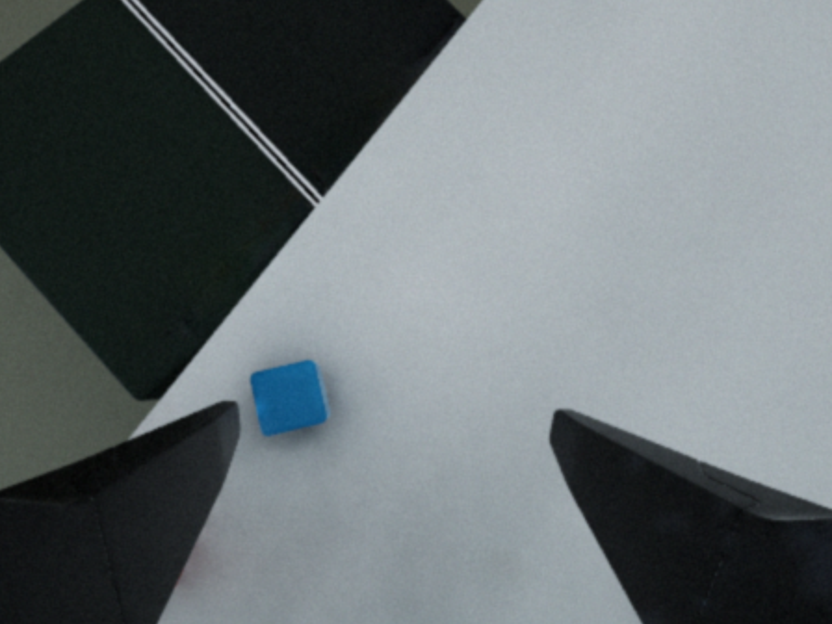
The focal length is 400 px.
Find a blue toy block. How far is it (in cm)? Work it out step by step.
Location: (286, 398)
Edges: (256, 405), (324, 389)
Apparent size = sqrt((324 - 256)^2 + (405 - 389)^2) = 70 px
Actual size ≈ 2.7 cm
Depth = focal length * actual size / apparent size = 400 * 2.7 / 70 = 15.4 cm
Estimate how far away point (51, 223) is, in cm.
50.1
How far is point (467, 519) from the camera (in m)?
0.18
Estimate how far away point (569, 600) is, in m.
0.18
